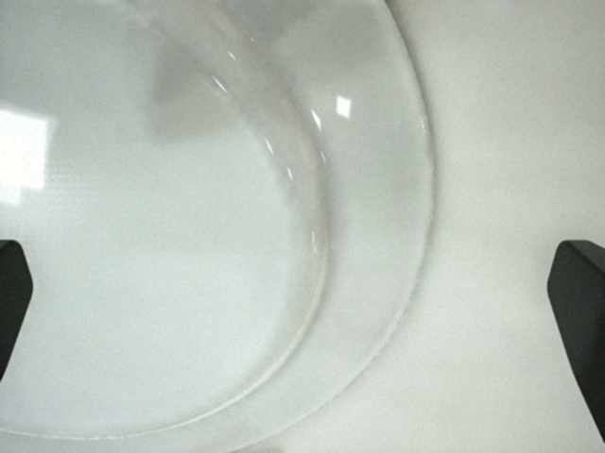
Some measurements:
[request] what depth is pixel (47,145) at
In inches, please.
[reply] About 4.4 inches.
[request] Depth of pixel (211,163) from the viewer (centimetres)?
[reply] About 11.2 centimetres.
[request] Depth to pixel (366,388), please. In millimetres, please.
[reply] About 165 millimetres.
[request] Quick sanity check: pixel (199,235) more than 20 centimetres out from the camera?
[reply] No.
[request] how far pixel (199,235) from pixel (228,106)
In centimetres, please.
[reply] About 3.1 centimetres.
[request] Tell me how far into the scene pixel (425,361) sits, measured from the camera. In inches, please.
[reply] About 6.2 inches.
